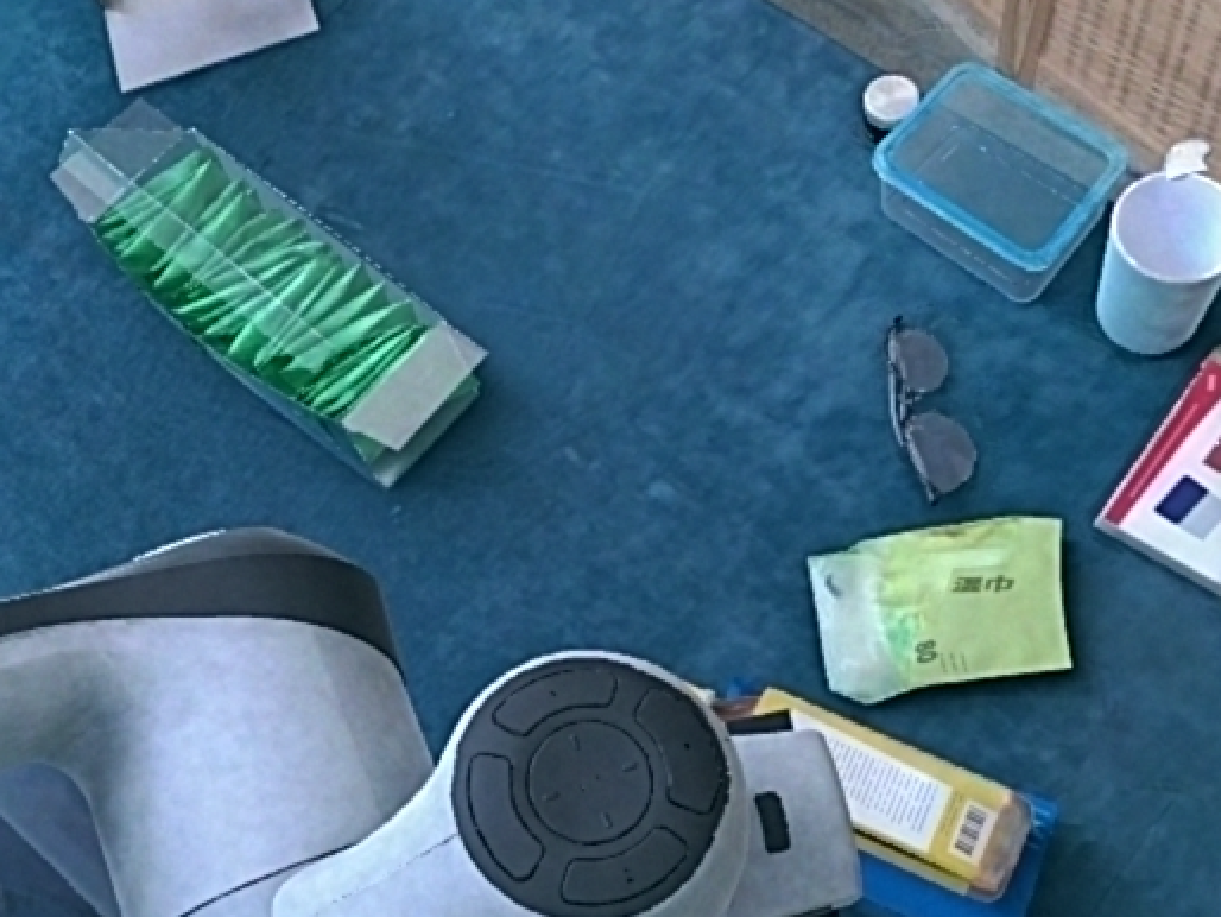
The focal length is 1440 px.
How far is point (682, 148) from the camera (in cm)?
104.6
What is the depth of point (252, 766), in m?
0.389
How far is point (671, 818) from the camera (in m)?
0.363
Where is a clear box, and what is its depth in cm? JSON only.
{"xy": [279, 298], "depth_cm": 84.0}
